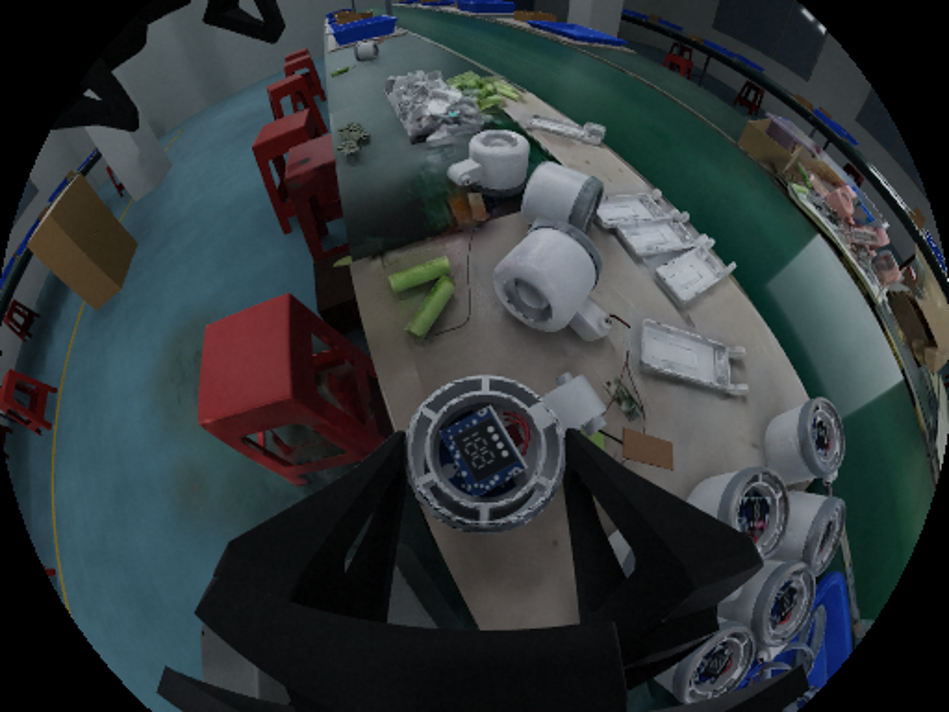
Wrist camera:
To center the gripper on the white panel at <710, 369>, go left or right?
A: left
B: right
B: right
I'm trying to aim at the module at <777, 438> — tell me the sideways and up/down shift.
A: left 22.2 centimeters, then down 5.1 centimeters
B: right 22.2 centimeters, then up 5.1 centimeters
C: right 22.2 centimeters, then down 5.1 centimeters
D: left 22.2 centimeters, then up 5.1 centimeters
C: right 22.2 centimeters, then down 5.1 centimeters
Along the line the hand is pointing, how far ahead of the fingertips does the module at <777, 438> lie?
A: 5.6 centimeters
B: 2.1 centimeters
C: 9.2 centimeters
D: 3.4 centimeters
D: 3.4 centimeters
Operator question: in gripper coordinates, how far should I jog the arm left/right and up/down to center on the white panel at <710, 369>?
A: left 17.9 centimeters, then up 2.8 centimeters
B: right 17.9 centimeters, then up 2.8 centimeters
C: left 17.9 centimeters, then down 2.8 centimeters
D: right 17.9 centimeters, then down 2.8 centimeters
D: right 17.9 centimeters, then down 2.8 centimeters
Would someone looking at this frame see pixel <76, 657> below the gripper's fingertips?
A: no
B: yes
B: yes
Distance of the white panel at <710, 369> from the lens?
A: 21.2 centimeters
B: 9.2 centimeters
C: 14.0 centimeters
A: 21.2 centimeters
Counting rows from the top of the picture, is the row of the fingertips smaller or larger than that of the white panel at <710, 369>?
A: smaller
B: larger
B: larger
